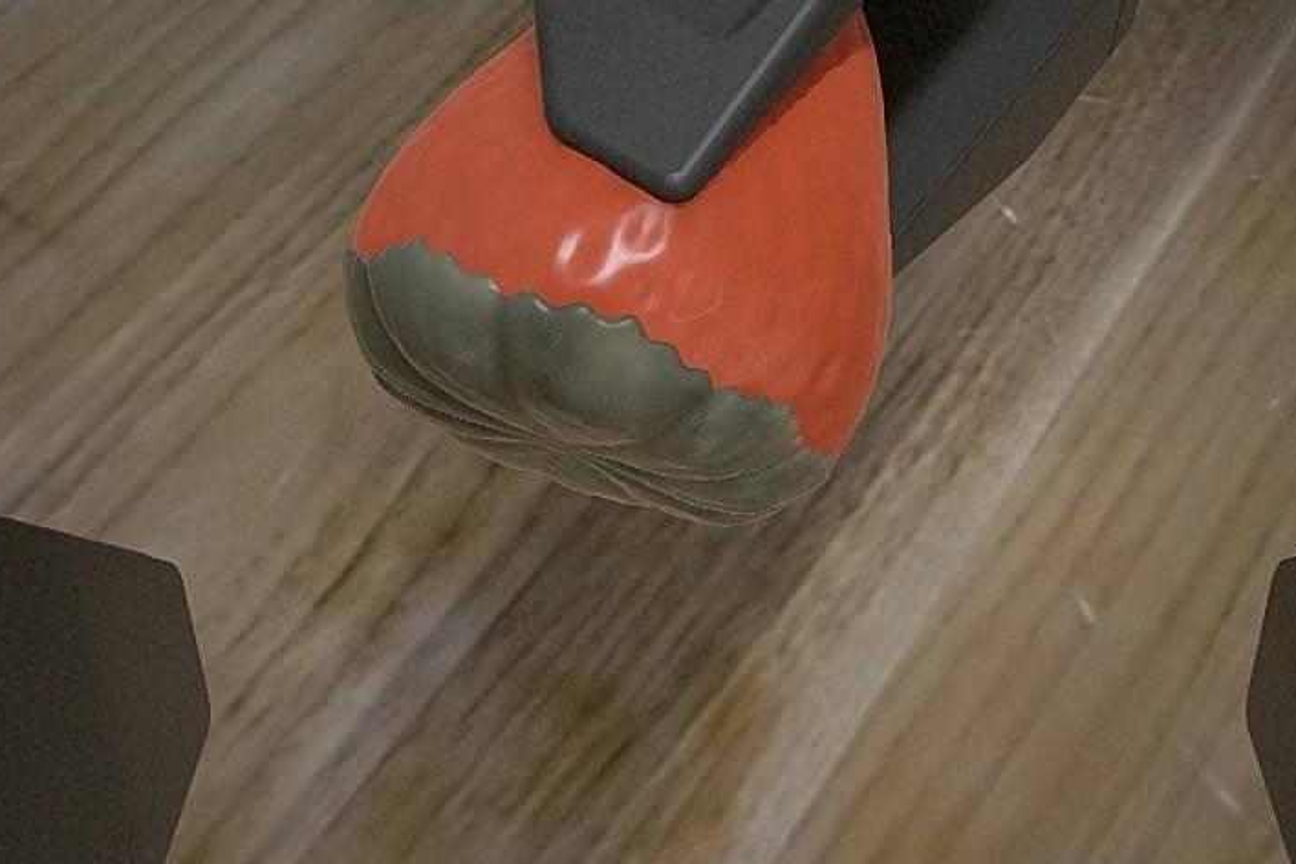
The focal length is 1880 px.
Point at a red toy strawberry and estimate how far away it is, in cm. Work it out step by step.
Pixel: (654, 308)
Endpoints: (342, 293), (891, 259)
Size in pixels = sqrt((891 - 342)**2 + (293 - 259)**2) = 550 px
True size ~ 4.2 cm
Depth = focal length * true size / size in pixels = 1880 * 4.2 / 550 = 14.4 cm
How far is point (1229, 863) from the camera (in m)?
0.281
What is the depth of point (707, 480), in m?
0.145
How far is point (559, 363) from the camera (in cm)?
13.2
